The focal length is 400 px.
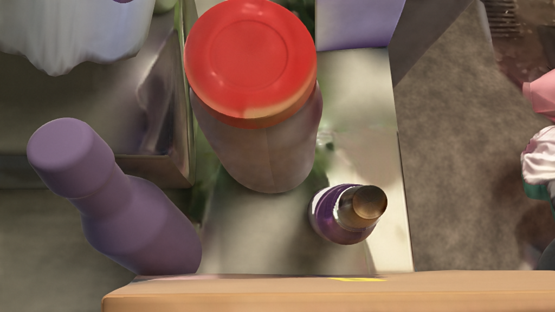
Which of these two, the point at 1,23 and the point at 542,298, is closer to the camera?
the point at 542,298

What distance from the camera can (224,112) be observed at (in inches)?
12.03

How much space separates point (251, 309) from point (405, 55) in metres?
0.961

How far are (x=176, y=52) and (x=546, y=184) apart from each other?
39.42 inches

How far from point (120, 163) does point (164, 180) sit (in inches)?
3.47

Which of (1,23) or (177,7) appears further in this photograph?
(177,7)

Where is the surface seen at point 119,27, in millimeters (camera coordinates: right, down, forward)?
(-124, -101, 313)

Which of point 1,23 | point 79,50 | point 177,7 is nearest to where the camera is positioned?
point 1,23

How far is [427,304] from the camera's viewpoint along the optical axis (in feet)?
0.587

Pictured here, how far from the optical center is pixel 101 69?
38.6 centimetres

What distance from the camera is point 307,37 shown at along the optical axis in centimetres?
32.6

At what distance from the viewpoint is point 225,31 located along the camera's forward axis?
0.332 metres

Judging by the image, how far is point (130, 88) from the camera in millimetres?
384

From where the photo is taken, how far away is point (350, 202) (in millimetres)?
353

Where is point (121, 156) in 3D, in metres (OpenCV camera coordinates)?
(-0.145, 0.001, 0.371)

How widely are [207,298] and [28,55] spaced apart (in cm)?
22.9

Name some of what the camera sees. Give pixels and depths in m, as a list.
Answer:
- purple bottle (334, 213): 0.398 m

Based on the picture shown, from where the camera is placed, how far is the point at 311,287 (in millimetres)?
215
